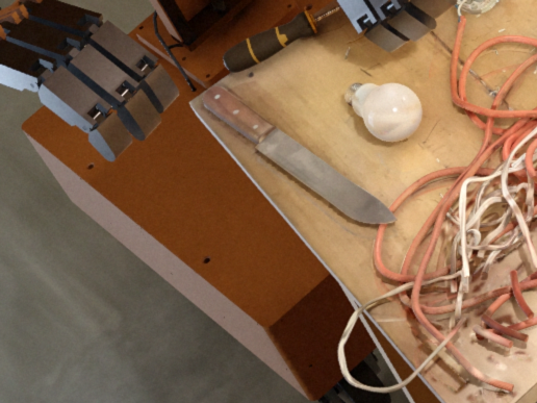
true width of the white light bulb at pixel (x=388, y=103) (cm) = 6
dist the large knife at pixel (x=254, y=125) to the white cord at pixel (x=461, y=234) (cm) = 37
